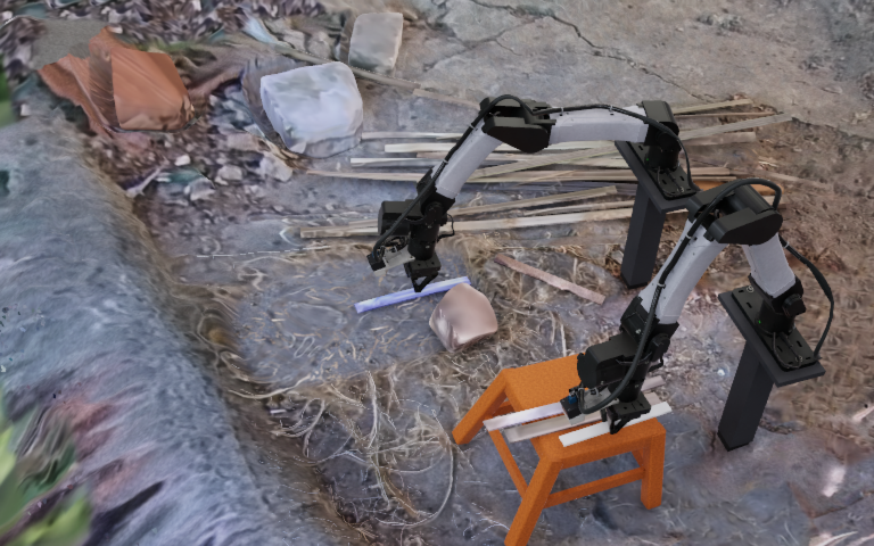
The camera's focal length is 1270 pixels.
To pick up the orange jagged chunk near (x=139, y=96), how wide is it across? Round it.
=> approximately 0.2m
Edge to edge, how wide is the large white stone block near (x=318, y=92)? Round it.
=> approximately 0.2m
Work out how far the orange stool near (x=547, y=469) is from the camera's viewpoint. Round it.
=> approximately 2.2m
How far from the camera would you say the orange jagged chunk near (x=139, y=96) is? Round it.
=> approximately 3.1m
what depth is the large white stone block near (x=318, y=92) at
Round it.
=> approximately 3.1m
